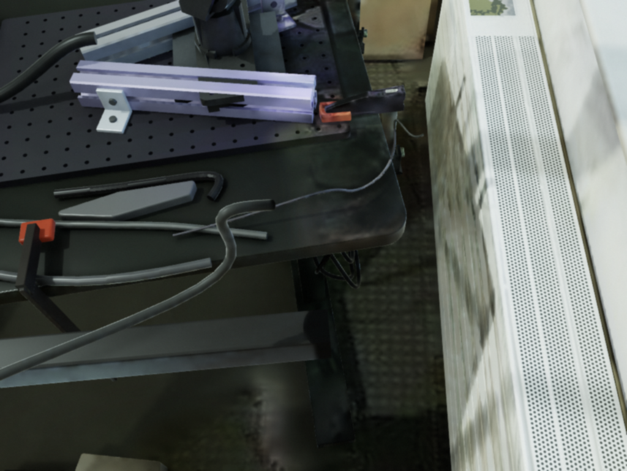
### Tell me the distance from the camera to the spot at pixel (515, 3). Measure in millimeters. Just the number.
1043

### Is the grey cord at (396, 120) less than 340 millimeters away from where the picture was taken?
no

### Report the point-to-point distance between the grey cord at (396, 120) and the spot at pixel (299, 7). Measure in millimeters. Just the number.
248

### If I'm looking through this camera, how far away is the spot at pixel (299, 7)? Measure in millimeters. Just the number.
841

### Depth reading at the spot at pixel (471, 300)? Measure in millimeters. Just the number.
929

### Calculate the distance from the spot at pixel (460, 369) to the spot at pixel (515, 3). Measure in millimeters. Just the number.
641

